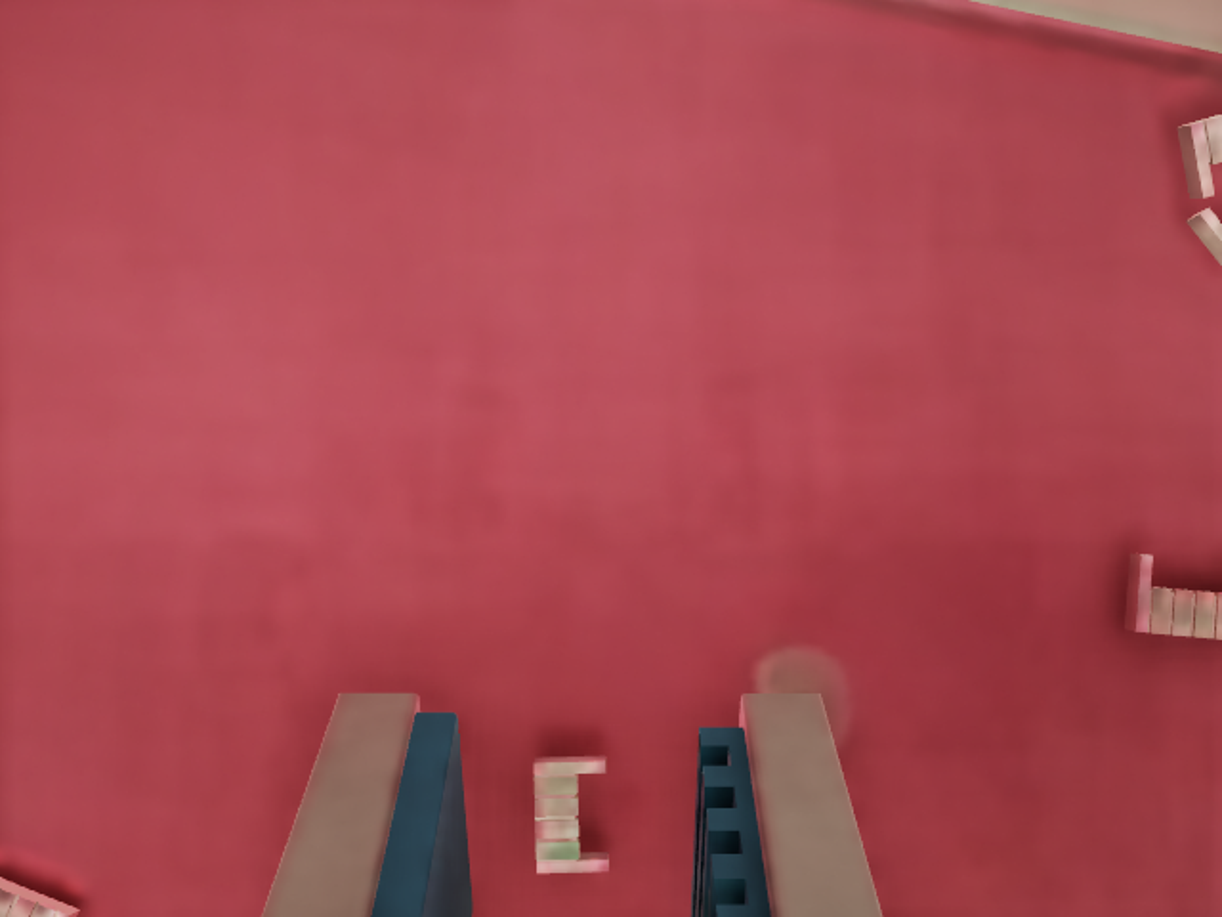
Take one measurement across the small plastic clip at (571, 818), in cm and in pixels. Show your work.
Real size ≈ 1.2 cm
Edge pixels: (571, 757), (571, 873)
Apparent size = 873 - 757 = 116 px
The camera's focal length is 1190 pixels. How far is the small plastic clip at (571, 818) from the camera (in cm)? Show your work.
Depth = focal length * real size / apparent size = 1190 * 1.2 / 116 = 12.3 cm
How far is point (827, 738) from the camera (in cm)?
8.3
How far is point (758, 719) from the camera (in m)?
0.09
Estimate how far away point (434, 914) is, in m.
0.08
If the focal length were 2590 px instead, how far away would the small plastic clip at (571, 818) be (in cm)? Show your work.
Depth = focal length * real size / apparent size = 2590 * 1.2 / 116 = 26.8 cm
